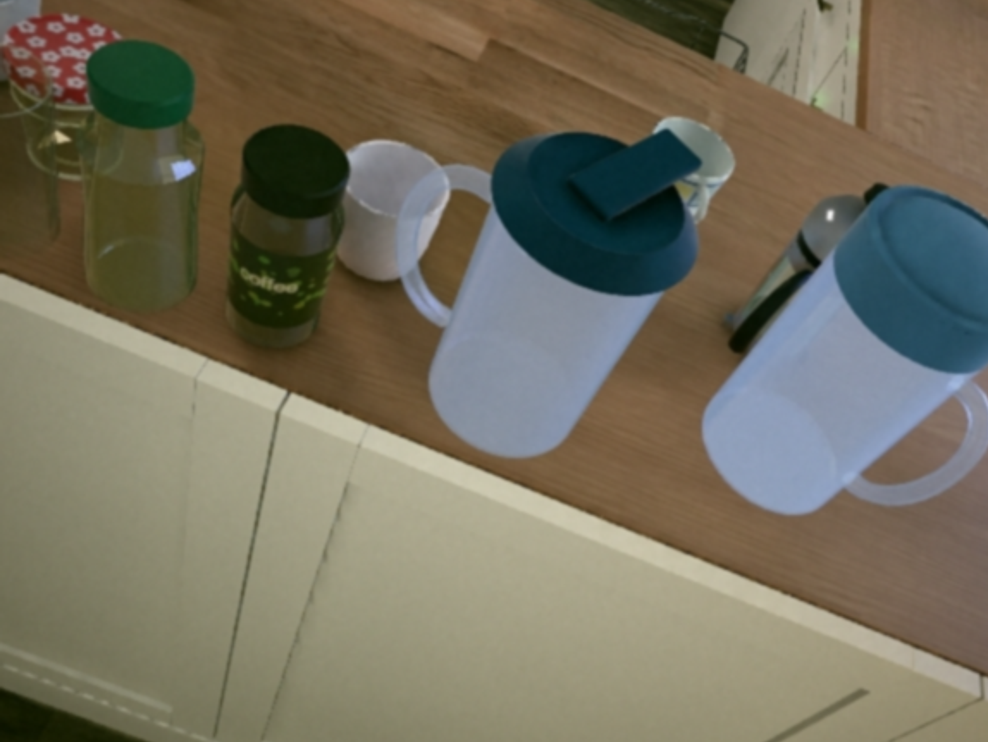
Prompt: How wide does the translucent pitcher at pixel (x=617, y=200) measure in inches? A rough figure will do.
Response: 5

Prompt: What distance is the clear jar at pixel (x=112, y=69) from the camera at in inches? A rough figure will do.
Response: 21

Prompt: what depth is the jar at pixel (x=277, y=283) at
[inches] A rough figure will do.
Response: 24

